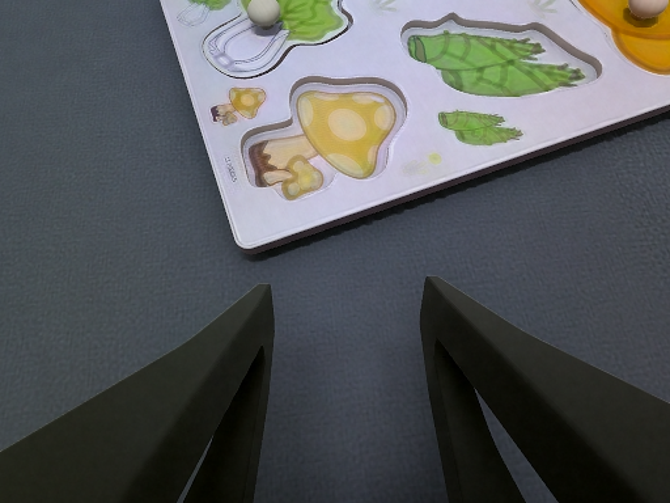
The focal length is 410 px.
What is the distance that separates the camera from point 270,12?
6.67 inches

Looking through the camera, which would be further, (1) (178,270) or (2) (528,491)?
(1) (178,270)

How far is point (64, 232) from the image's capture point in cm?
15.3

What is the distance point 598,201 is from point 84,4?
24.3 cm

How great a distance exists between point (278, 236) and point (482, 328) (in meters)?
0.09

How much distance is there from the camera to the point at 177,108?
173 mm

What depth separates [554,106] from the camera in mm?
157

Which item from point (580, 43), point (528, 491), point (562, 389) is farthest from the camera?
point (580, 43)

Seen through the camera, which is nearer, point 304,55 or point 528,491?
point 528,491

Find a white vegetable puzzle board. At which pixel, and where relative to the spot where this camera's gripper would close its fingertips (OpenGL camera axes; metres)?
(484, 84), offset (0.058, 0.079, -0.068)

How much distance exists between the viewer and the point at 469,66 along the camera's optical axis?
171 millimetres

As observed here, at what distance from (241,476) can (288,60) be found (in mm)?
153

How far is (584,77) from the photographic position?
0.547 feet

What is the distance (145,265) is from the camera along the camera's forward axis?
0.483ft

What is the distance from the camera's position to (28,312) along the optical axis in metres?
0.14

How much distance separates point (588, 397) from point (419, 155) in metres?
0.12

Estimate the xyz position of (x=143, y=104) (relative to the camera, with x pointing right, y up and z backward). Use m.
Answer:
(-0.081, 0.062, -0.174)

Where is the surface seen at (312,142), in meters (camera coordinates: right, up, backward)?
(-0.009, 0.042, -0.158)
